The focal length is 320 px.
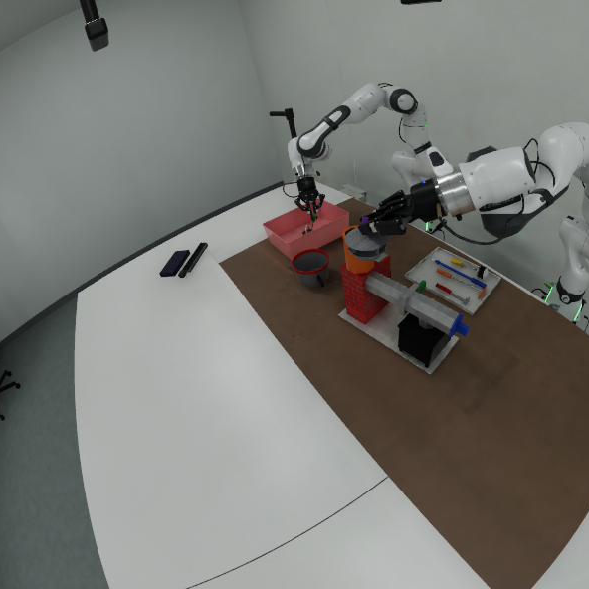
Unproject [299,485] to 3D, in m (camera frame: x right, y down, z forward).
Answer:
(0.012, 0.454, 0.662)

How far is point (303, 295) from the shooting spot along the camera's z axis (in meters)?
1.146

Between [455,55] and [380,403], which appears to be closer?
[380,403]

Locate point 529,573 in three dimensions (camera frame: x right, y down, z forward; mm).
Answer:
(518, 610, 357)

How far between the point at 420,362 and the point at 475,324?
9.51 inches

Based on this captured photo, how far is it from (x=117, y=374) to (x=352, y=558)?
3.252 ft

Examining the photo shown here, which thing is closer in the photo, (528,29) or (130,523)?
(130,523)

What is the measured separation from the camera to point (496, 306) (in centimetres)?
91.4

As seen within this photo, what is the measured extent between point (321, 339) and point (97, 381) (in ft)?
2.875

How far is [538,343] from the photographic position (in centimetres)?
76.8

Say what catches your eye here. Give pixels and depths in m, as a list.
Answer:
- bucket (310, 268): 1.247 m
- toy furnace (409, 332): 0.783 m
- tray (430, 273): 1.091 m
- lid (362, 249): 0.613 m

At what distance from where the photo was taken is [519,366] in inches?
29.04

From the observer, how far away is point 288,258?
133.8cm

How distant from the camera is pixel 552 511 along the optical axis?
438 mm

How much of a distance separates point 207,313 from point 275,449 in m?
0.613

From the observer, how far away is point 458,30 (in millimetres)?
1000

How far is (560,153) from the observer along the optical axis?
452 mm

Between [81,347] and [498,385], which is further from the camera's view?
[81,347]
